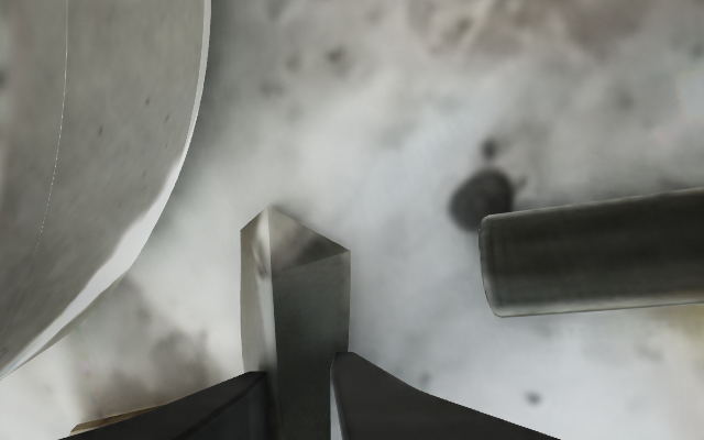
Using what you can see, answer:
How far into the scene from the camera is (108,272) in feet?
0.229

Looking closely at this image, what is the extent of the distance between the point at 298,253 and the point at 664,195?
42 mm

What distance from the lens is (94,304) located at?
0.075 m

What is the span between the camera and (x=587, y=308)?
0.216ft

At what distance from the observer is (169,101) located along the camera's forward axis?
6.4 centimetres

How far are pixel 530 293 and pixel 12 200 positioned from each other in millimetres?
49

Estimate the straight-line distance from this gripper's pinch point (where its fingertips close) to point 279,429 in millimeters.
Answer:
5

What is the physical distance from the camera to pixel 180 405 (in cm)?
5.9

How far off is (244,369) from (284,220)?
0.076 ft

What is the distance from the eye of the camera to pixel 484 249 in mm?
67

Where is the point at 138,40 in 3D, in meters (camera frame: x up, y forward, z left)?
(0.016, 0.055, 0.019)

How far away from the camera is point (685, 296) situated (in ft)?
0.203

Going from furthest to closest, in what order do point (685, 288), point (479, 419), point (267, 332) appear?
point (267, 332)
point (685, 288)
point (479, 419)

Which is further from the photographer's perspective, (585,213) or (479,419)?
(585,213)

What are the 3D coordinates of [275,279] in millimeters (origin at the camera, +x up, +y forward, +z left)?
(-7, 79, 10)

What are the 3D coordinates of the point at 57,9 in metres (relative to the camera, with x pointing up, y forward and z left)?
(0.014, 0.043, 0.020)

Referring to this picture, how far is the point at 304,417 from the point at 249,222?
0.089 feet

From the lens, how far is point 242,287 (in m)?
0.086

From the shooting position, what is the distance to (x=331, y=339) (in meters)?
0.084

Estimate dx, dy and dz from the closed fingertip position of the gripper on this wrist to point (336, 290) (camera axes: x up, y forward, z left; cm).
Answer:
(1.6, -0.5, -0.5)

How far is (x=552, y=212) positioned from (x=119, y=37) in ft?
0.150

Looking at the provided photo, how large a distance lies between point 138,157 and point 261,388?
0.110 feet

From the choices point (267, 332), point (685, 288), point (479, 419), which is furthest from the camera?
point (267, 332)

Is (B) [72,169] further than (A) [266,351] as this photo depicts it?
No

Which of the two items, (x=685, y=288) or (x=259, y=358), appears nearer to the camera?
(x=685, y=288)

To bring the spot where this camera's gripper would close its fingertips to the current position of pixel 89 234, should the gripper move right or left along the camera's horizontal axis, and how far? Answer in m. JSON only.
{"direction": "left", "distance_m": 0.018}
